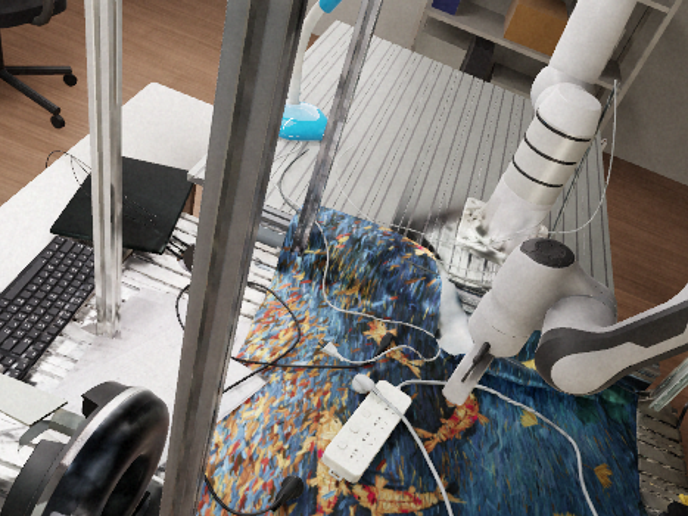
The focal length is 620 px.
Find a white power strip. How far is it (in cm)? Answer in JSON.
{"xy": [373, 422], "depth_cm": 109.7}
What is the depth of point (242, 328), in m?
1.194
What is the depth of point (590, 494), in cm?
115.9
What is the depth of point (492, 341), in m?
0.893
